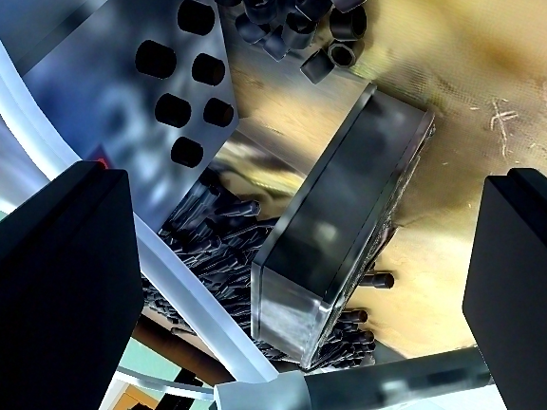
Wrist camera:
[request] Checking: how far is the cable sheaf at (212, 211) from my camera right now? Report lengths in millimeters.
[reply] About 440 mm.
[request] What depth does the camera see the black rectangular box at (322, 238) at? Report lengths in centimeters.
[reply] About 22.1 cm.
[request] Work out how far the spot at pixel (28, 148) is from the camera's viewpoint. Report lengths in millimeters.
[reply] About 159 mm.
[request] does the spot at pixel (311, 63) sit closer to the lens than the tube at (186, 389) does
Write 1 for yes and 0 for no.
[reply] 0
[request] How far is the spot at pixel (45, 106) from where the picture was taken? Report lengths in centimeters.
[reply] About 19.8 cm.
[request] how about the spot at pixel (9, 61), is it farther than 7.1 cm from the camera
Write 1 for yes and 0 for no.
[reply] 1
